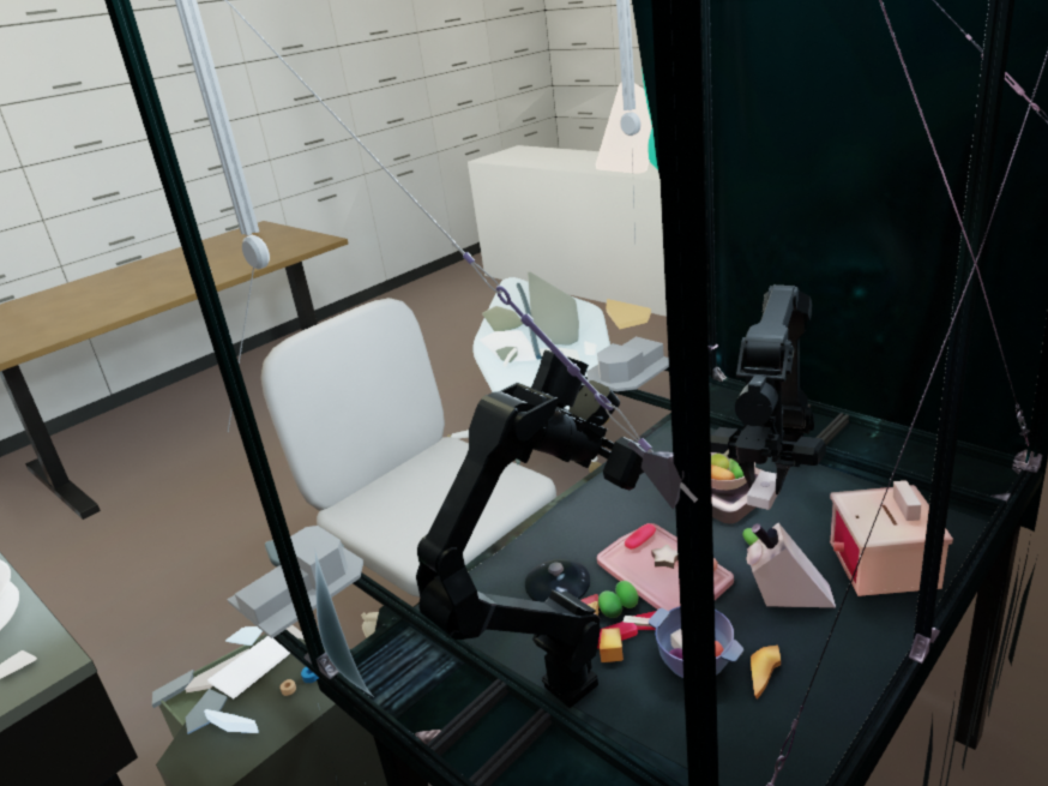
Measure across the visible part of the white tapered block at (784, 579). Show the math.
Real size ≈ 14.7 cm
Edge pixels: (755, 542), (807, 607)
Size in the image = √((807 − 755)² + (607 − 542)²) = 83 px
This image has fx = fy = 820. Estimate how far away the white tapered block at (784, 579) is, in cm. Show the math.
Depth = focal length × real size ÷ size in the image = 820 × 14.7 ÷ 83 = 145.2 cm
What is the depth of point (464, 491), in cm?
99.4
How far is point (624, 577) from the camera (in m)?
1.468
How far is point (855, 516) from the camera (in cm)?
140.4
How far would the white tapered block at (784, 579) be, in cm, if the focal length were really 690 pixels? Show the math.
Depth = focal length × real size ÷ size in the image = 690 × 14.7 ÷ 83 = 122.2 cm
